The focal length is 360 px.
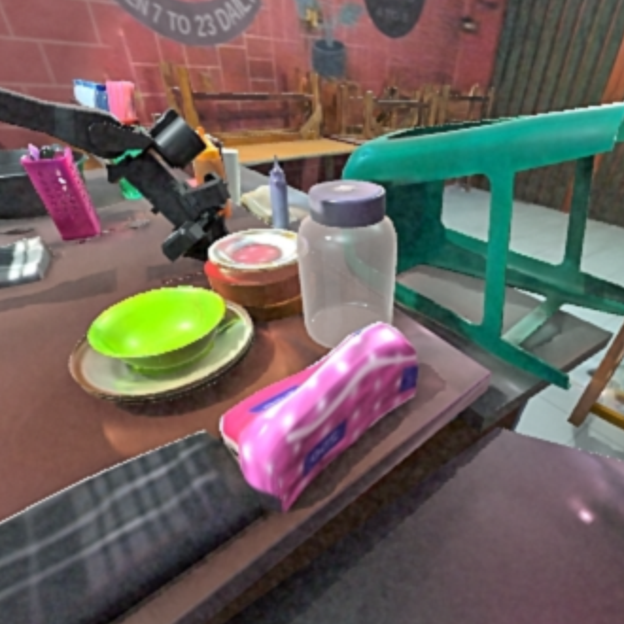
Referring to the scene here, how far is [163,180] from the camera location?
0.626 m

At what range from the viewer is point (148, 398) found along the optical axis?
0.401 meters

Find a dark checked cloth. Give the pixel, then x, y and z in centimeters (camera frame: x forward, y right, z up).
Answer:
(36, 581), at (26.9, -18.8, -19.3)

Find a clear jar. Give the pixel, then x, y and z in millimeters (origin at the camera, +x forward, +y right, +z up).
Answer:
(343,267), at (418, 44, 47)

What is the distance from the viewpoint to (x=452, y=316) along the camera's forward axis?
560 millimetres

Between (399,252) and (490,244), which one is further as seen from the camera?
(399,252)

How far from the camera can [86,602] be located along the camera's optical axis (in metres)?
0.250

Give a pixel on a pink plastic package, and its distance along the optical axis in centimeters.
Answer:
[350,382], 32.4 centimeters

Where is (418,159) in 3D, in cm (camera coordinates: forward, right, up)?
(52.6, 16.4, 21.5)

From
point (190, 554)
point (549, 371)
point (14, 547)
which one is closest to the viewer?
point (190, 554)

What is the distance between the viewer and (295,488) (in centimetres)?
30.9

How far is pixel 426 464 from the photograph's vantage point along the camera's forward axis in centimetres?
45.1

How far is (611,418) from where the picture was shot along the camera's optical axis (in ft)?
4.003

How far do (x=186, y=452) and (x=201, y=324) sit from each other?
205 millimetres

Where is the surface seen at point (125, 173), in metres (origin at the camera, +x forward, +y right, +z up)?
(0.616, -0.263, 0.201)

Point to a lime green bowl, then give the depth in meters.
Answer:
[197, 318], 0.522 meters

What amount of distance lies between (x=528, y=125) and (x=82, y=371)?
1.858ft

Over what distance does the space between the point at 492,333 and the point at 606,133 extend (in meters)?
0.275

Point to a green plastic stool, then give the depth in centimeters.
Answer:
(413,207), 84.8 centimeters

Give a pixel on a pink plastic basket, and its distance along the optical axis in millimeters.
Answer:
[91,227], 901 millimeters

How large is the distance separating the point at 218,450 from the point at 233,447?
0.083 feet

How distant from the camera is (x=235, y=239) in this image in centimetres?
61.7
